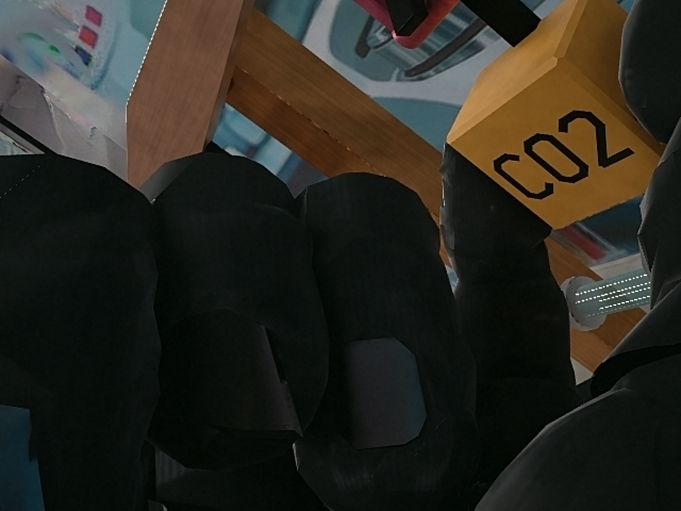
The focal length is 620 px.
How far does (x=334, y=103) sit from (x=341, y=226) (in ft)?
0.398

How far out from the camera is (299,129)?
18.3 centimetres

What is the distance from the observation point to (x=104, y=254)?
0.149 feet

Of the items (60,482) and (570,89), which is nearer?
(60,482)

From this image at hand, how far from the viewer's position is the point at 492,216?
117 millimetres

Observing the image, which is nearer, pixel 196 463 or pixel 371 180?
pixel 196 463

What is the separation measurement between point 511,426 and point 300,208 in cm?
5.0

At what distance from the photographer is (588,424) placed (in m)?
0.040

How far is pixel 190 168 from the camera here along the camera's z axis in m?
0.071

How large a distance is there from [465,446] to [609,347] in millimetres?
167

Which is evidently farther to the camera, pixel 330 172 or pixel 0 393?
pixel 330 172

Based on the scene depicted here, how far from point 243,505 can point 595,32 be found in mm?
81

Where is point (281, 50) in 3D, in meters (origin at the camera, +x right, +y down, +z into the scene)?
(-0.017, -0.059, 0.180)

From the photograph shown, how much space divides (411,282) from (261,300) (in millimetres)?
18

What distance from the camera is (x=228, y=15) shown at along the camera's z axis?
119mm

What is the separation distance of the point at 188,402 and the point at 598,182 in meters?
0.081

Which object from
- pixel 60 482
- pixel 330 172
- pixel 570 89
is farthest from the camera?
pixel 330 172

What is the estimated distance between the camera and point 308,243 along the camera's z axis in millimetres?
64

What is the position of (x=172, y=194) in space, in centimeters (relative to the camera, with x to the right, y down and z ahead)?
(-1.8, -0.6, 6.6)

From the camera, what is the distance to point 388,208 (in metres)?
0.072

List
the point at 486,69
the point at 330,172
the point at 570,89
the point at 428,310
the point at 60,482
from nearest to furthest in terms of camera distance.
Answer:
1. the point at 60,482
2. the point at 428,310
3. the point at 570,89
4. the point at 486,69
5. the point at 330,172

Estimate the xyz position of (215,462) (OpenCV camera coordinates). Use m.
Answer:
(-0.009, 0.015, 0.044)

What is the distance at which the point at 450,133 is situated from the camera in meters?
0.109
